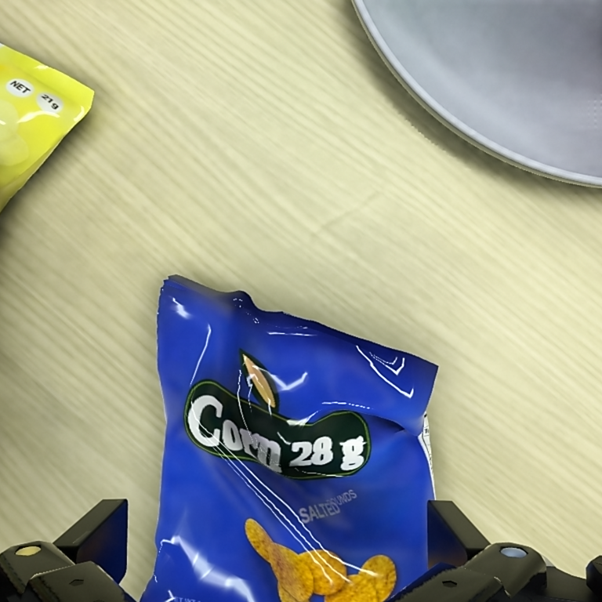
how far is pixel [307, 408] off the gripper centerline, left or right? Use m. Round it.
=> Probably 0.01 m to the right.
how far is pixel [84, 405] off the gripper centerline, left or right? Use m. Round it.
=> Probably 0.09 m to the left.
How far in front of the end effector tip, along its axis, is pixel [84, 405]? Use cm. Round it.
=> About 8 cm, forward only.
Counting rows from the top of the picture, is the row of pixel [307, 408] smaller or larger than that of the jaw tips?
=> The row number is smaller for pixel [307, 408].
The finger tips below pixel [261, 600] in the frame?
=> No.
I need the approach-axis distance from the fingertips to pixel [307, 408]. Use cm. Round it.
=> About 3 cm along the axis.
